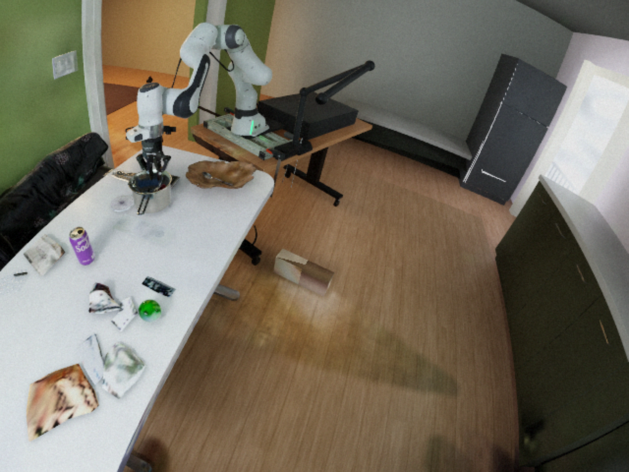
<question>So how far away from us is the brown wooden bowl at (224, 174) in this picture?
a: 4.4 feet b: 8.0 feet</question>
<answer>a: 4.4 feet</answer>
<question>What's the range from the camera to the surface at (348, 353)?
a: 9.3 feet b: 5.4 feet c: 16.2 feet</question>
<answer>b: 5.4 feet</answer>
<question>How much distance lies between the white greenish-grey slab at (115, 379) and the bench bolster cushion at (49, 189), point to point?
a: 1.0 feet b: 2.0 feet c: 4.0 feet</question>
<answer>c: 4.0 feet</answer>
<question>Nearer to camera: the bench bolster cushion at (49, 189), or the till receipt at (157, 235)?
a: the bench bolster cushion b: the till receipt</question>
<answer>b: the till receipt</answer>
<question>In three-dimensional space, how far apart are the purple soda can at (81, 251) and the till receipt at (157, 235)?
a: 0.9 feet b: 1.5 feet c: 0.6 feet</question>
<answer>a: 0.9 feet</answer>
